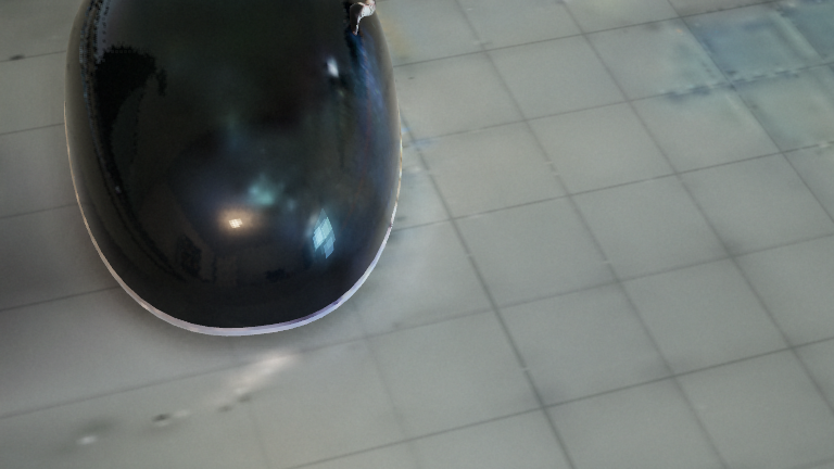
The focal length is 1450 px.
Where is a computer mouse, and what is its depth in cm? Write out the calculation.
Pixel: (288, 127)
Opposite edges: (70, 167), (401, 167)
Apparent size = 401 − 70 = 331 px
True size ≈ 6.4 cm
Depth = focal length × true size ÷ apparent size = 1450 × 6.4 ÷ 331 = 28.0 cm
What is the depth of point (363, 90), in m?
0.280
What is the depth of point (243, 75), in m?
0.268
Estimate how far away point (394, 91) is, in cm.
29.9
